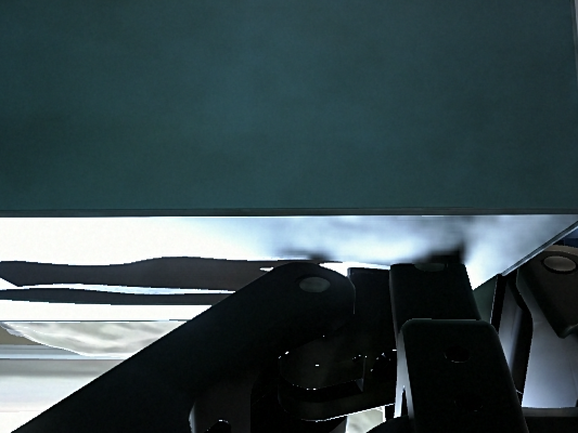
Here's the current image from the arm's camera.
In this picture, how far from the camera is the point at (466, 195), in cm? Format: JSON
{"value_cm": 9.6}
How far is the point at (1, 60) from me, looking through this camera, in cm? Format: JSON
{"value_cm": 10.0}
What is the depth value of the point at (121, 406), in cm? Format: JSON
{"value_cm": 9.6}
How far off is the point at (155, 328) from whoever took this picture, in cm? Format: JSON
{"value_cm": 96.9}
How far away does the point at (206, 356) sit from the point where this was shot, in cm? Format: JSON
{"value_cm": 10.6}
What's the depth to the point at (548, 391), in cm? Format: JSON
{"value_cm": 11.6}
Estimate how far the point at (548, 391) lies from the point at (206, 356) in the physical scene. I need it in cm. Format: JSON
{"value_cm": 4.8}
